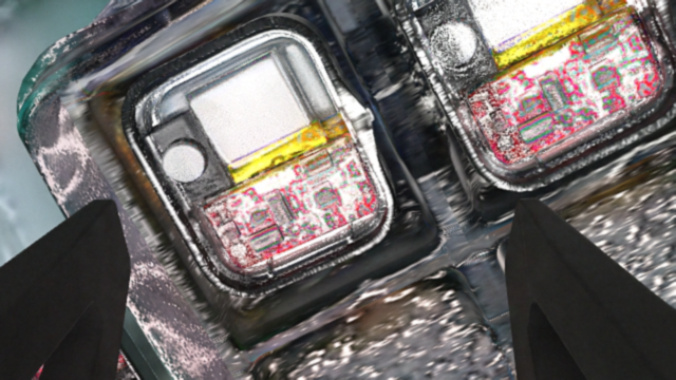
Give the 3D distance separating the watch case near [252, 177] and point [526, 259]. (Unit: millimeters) I'd say 53 mm.
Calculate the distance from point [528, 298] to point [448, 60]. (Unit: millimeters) Roughly 42 mm in a straight line.
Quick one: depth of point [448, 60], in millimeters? Close to 121 mm.
